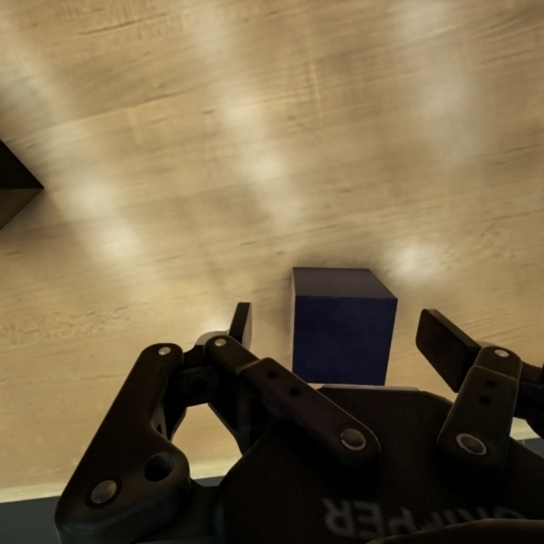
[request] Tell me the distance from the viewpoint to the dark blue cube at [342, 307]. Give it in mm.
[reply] 142 millimetres
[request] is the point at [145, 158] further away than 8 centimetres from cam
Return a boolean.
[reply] true
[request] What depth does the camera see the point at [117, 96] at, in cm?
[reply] 16 centimetres
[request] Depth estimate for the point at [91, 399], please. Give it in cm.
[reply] 23 centimetres
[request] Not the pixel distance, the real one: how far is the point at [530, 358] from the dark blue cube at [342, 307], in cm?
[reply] 16 centimetres
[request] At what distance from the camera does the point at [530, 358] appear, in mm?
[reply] 203 millimetres
